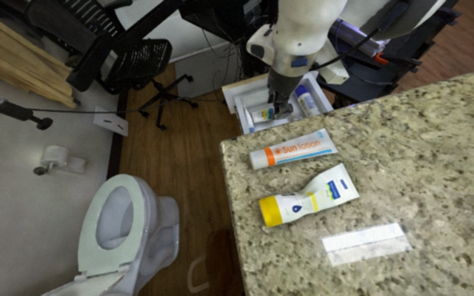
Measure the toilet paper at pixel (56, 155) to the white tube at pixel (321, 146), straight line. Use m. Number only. 1.33
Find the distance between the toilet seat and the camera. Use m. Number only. 0.66
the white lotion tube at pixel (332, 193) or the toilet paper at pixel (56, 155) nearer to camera white lotion tube
